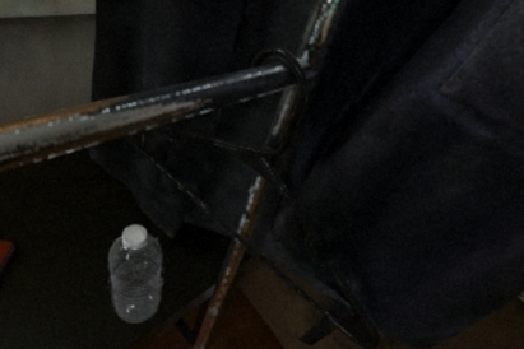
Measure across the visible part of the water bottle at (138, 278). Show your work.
True size ≈ 6.9 cm
Edges: (109, 280), (162, 277)
Size in pixels = sqrt((162 - 109)^2 + (280 - 277)^2) = 53 px
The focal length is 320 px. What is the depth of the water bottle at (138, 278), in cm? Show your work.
Distance from the camera = focal length * true size / size in pixels = 320 * 6.9 / 53 = 41.7 cm
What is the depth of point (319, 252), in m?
0.390
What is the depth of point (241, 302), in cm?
104.1
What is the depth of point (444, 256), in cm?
28.4
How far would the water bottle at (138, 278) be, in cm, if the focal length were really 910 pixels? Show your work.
Distance from the camera = focal length * true size / size in pixels = 910 * 6.9 / 53 = 118.5 cm
